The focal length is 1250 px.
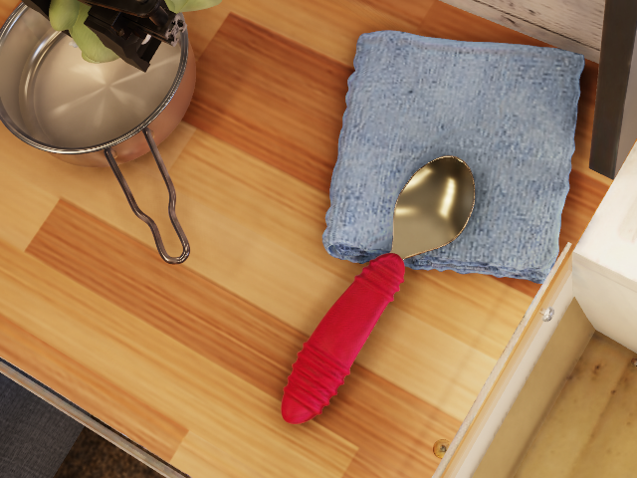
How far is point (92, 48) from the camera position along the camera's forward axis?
1.688ft

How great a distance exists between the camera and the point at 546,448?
598 millimetres

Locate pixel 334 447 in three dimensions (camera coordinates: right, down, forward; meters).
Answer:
(0.007, 0.086, 0.516)

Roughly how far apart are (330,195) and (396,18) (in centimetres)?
9.5

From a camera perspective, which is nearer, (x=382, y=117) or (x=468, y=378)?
(x=468, y=378)

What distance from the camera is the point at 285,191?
0.561 meters

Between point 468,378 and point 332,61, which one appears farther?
point 332,61

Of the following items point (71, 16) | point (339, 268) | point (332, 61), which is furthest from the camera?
point (332, 61)

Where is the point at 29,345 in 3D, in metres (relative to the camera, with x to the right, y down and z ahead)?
(-0.130, 0.048, 0.559)

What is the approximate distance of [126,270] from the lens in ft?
1.846

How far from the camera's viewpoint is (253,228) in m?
0.558

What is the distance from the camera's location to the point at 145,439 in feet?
1.749

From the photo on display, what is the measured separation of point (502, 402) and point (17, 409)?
0.562 m

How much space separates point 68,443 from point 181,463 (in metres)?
0.596

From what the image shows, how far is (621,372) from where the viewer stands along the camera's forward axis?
60.6 cm

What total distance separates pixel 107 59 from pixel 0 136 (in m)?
0.105

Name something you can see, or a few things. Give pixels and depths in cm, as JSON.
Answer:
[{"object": "spoon", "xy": [417, 214], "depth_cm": 53.5}]

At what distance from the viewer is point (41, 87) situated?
1.985 feet
